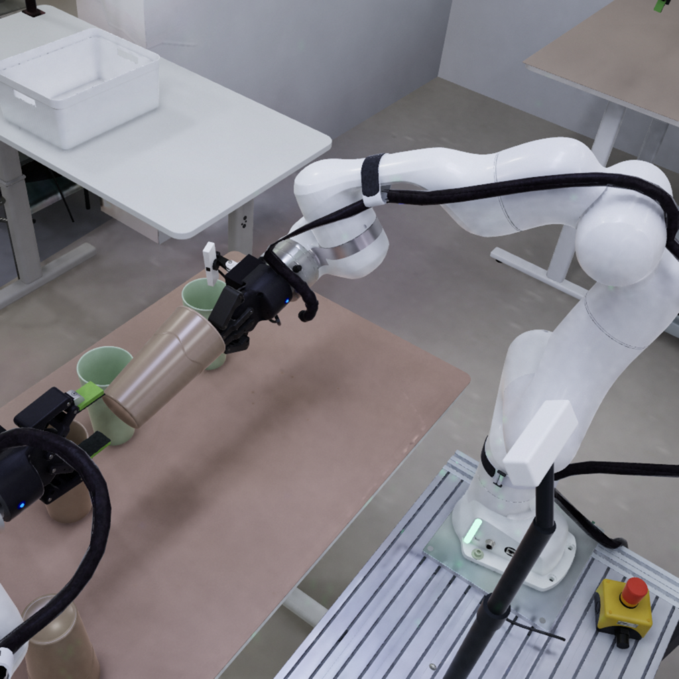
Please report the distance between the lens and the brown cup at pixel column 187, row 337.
About 1.08 m
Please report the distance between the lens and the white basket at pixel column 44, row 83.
About 2.14 m
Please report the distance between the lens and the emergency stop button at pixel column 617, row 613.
About 1.33 m
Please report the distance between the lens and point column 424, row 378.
About 1.56 m
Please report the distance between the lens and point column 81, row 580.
About 0.80 m
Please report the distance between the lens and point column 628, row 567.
About 1.46 m
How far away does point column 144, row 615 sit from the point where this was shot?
About 1.16 m
